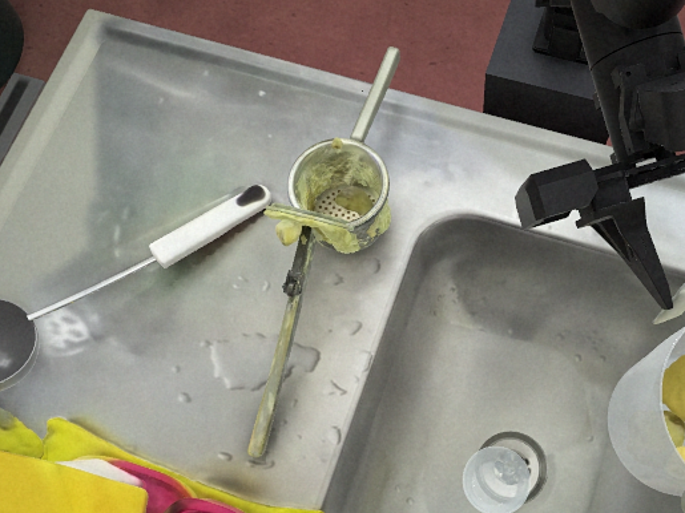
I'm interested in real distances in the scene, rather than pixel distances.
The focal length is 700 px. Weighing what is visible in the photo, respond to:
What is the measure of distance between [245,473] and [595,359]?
0.396m

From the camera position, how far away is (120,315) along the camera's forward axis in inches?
26.37

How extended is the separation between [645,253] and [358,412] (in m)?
0.306

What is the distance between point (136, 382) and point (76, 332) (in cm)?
7.6

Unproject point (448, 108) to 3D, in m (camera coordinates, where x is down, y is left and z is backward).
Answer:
(-0.147, -0.107, -0.700)

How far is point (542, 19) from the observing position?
0.724 metres

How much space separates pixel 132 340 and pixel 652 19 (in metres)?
0.503

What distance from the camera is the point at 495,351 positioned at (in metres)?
0.766

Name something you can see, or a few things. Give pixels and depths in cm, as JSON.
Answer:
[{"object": "metal potato ricer", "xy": [334, 180], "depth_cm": 67.7}, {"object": "yellow sponge", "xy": [52, 512], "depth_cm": 55.3}]

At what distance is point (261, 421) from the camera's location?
1.930 feet

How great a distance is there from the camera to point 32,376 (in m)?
0.659

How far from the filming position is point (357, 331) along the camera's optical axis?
63.3 centimetres

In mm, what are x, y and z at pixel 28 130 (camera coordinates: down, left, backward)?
(-123, 309, -752)

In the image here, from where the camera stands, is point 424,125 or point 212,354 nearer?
point 212,354

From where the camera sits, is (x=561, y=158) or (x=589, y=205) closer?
(x=589, y=205)

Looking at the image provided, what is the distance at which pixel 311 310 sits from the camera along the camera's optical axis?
2.121ft

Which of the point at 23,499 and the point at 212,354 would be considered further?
the point at 212,354

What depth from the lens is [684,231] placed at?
2.049 feet
